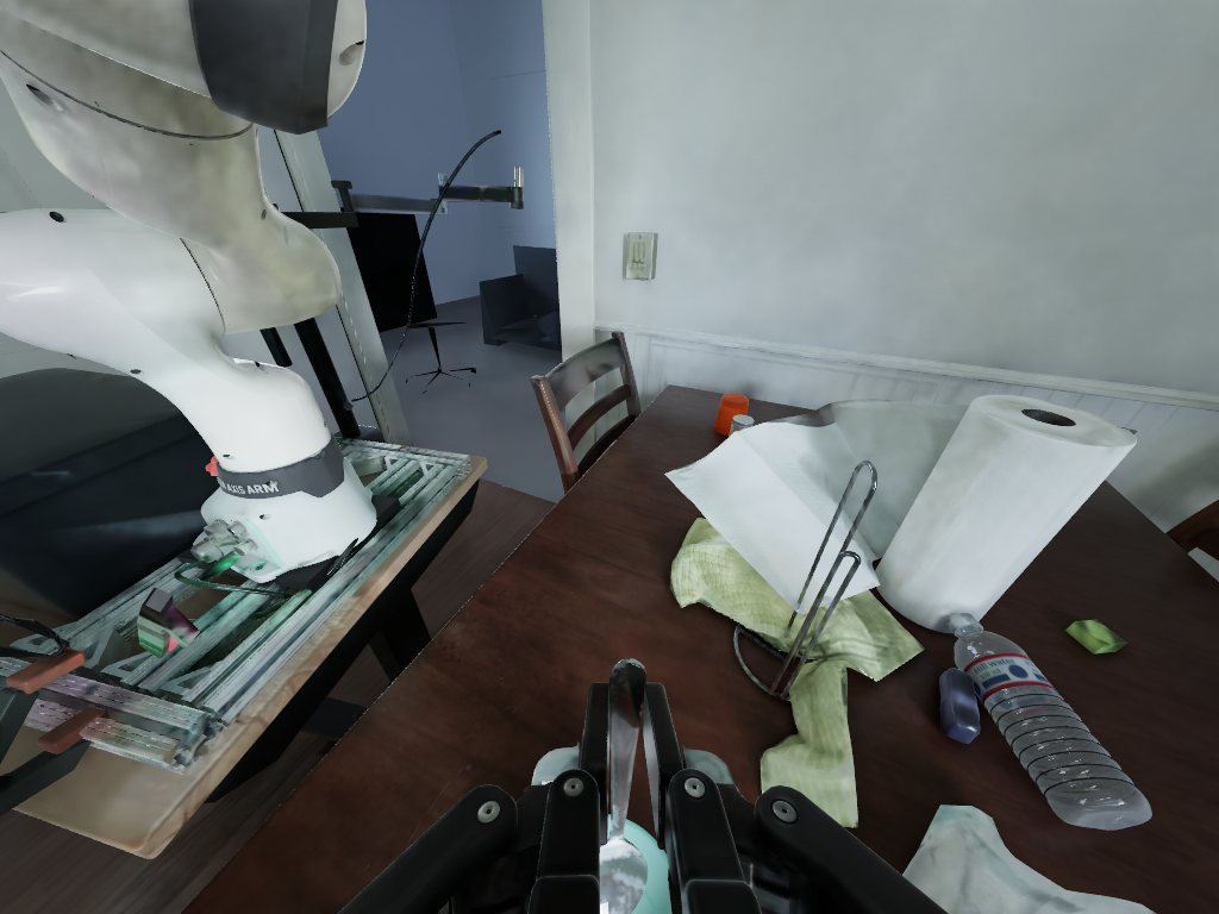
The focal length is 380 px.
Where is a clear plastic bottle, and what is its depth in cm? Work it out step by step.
Position in the image: (1049, 722)
Edge pixels: (1016, 755), (1072, 709)
Span in pixels = sqrt((1072 - 1016)^2 + (755 - 709)^2) = 72 px
True span: about 6.8 cm
Distance = focal length * true span / span in pixels = 380 * 6.8 / 72 = 35.9 cm
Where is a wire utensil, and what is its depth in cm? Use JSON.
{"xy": [824, 589], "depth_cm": 31.7}
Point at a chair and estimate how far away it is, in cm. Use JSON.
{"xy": [549, 399], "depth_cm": 74.0}
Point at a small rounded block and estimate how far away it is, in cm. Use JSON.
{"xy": [958, 695], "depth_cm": 39.4}
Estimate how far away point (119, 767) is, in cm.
35.2
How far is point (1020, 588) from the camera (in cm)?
55.0
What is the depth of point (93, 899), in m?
0.787
